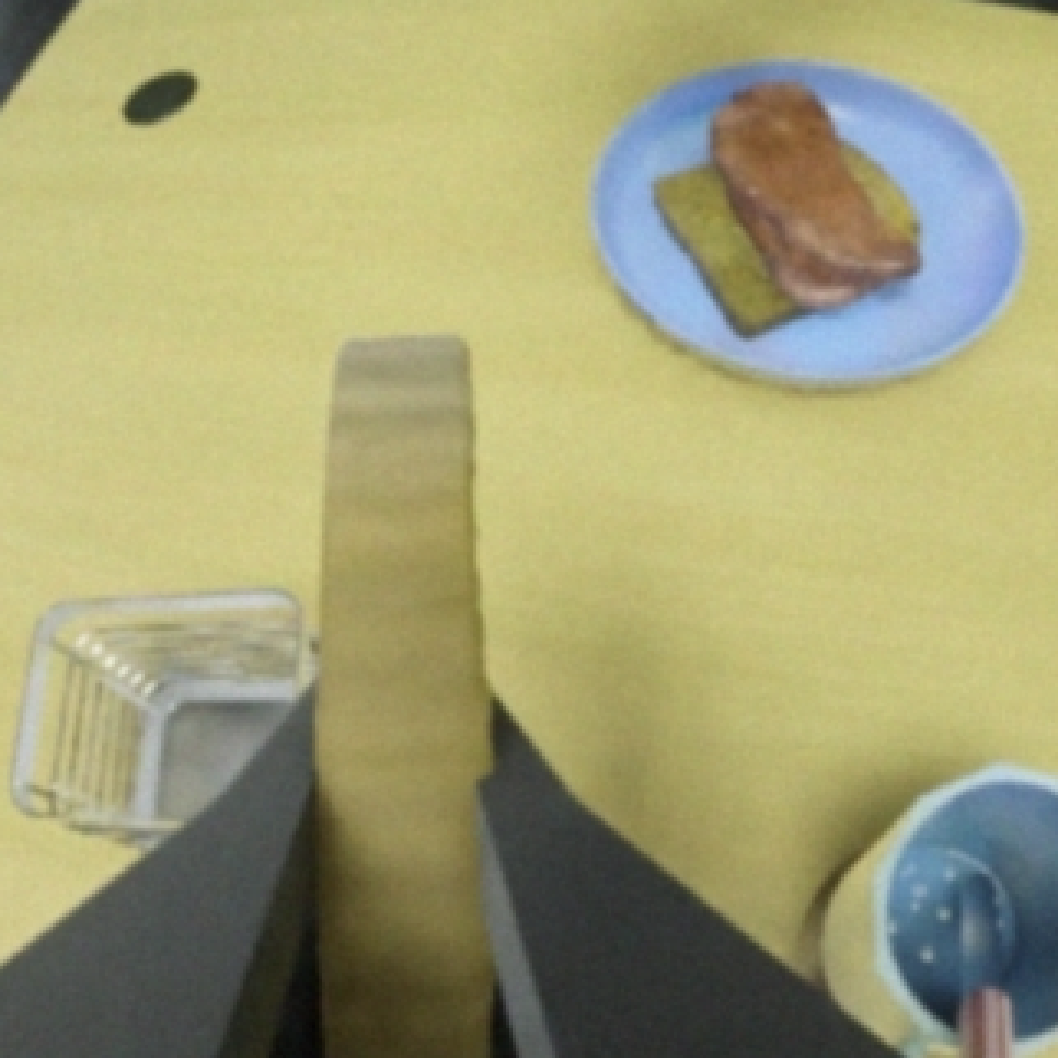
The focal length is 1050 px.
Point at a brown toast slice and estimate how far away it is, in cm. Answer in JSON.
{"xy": [405, 829], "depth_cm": 8.2}
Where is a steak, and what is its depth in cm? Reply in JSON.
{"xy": [757, 129], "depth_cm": 45.2}
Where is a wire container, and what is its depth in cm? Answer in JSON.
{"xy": [172, 790], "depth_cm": 42.6}
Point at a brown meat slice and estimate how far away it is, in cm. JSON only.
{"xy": [813, 287], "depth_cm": 42.7}
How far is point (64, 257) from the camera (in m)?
0.60
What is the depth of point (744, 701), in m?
0.39
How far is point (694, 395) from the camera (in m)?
0.46
